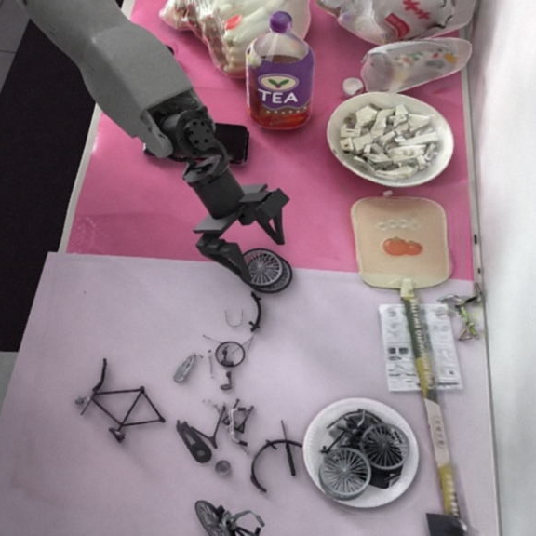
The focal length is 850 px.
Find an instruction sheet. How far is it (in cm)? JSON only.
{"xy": [402, 359], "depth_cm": 118.2}
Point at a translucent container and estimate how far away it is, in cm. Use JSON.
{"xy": [392, 65], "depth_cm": 142.8}
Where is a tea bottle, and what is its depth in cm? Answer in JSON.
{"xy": [288, 62], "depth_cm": 128.9}
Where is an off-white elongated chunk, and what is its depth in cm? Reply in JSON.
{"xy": [396, 158], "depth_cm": 135.5}
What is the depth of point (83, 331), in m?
1.149
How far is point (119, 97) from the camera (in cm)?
109.6
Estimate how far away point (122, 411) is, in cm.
108.9
